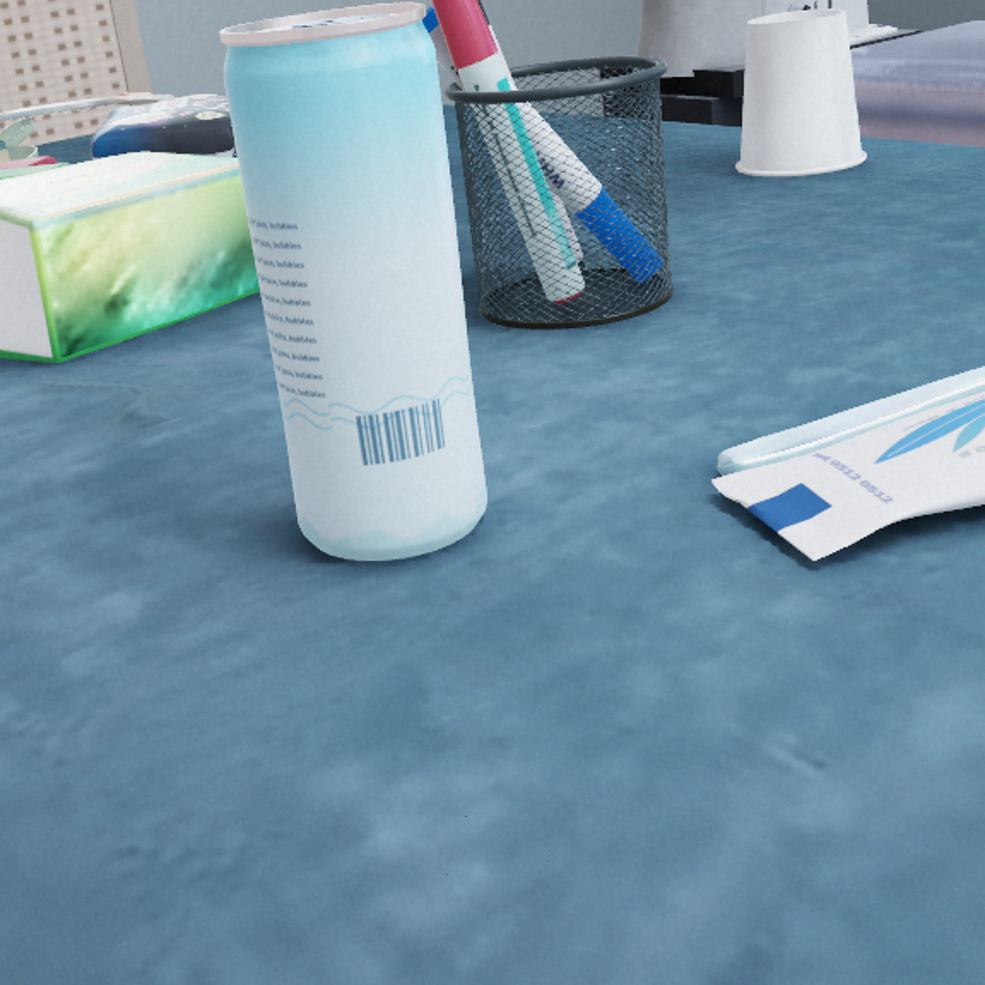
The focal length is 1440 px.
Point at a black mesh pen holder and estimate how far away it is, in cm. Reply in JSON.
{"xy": [587, 312], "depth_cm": 58.1}
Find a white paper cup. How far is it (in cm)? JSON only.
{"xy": [792, 60], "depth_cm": 78.6}
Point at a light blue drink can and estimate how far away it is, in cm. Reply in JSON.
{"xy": [363, 495], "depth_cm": 38.9}
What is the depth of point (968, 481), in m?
0.372
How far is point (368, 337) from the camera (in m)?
0.372
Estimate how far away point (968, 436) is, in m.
0.386
